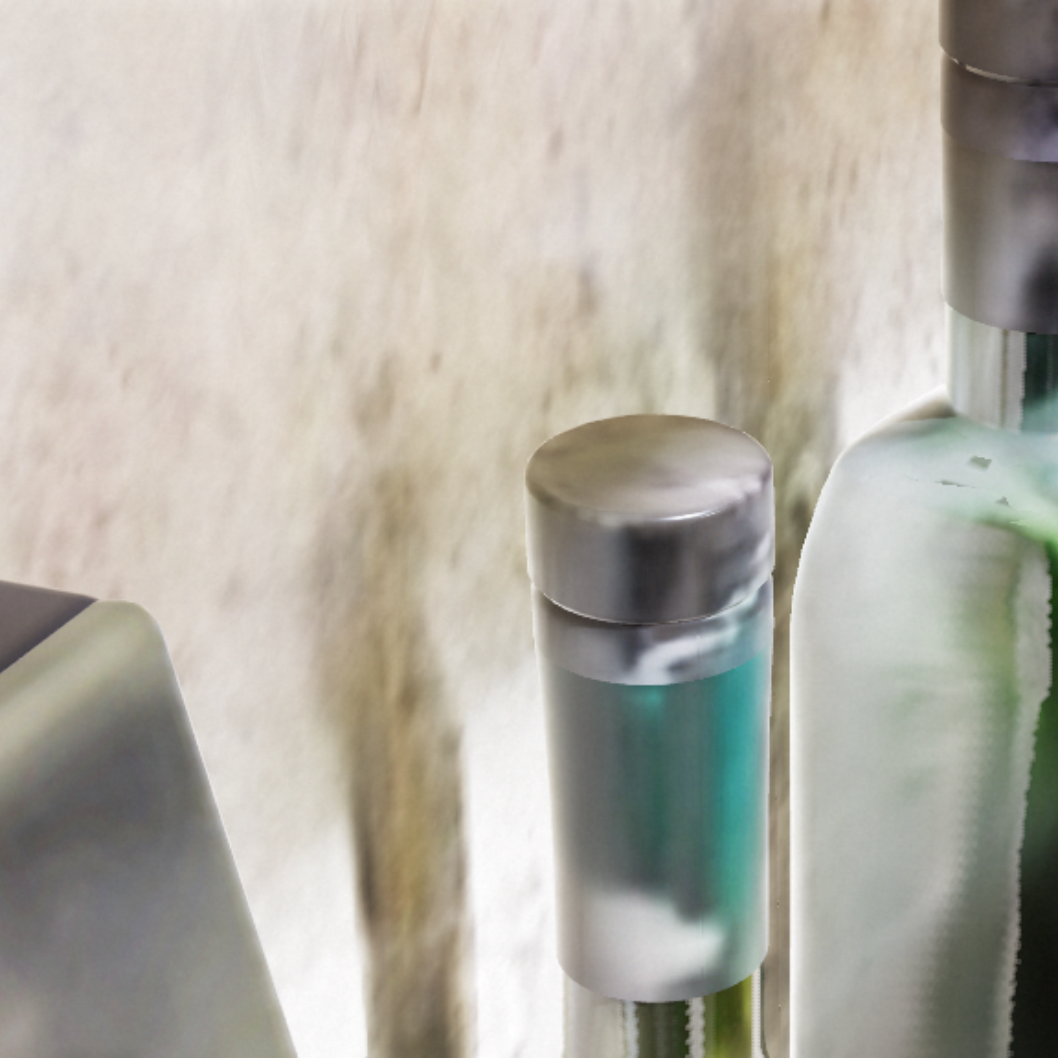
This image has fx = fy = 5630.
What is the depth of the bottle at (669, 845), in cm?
70.7
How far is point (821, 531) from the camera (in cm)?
80.8
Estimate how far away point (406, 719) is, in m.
0.75
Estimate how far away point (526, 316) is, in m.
0.77
